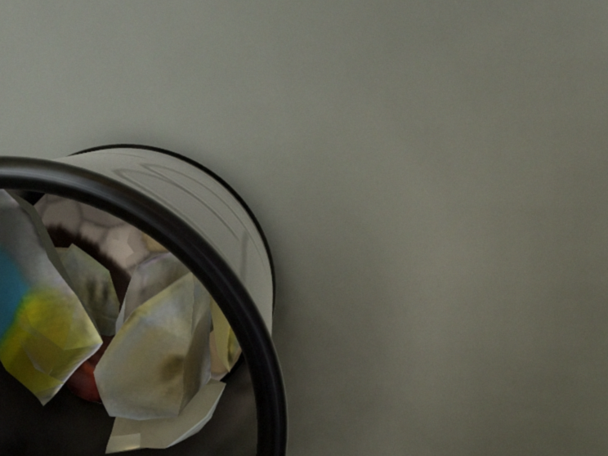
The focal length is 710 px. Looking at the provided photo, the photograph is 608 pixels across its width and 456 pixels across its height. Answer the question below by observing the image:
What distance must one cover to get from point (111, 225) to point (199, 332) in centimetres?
3.8

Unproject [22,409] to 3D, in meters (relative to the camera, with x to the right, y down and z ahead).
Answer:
(-0.078, 0.050, 0.197)

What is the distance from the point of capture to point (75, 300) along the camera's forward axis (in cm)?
16.5

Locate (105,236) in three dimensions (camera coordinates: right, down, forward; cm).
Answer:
(-5.2, 0.2, 18.7)

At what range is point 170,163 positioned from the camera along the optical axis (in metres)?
0.19

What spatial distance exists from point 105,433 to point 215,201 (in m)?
0.08

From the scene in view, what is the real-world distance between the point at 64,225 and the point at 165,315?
0.139 ft

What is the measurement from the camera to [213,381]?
7.37 inches

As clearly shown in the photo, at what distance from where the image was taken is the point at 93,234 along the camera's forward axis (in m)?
0.19

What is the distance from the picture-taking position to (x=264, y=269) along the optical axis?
18.5cm

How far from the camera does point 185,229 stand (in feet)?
0.37

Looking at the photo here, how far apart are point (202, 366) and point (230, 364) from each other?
1.1cm

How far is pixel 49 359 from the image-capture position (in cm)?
17.0

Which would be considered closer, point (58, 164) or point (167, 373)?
point (58, 164)

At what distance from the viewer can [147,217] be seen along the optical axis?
11.2 centimetres

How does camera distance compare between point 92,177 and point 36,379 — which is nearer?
point 92,177
